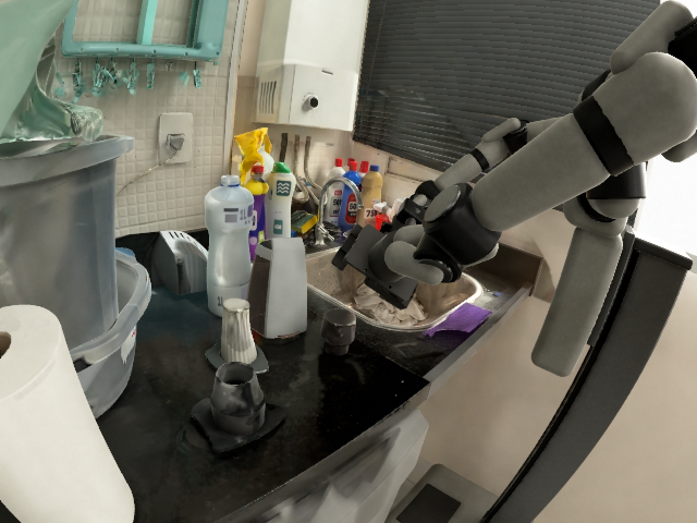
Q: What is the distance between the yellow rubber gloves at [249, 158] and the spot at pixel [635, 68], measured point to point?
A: Approximately 30.7 in.
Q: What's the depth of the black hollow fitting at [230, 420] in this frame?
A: It's roughly 14.0 in from the lens.
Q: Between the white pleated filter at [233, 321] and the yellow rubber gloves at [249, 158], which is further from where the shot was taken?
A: That would be the yellow rubber gloves.
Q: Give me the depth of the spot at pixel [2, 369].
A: Approximately 5.4 in.
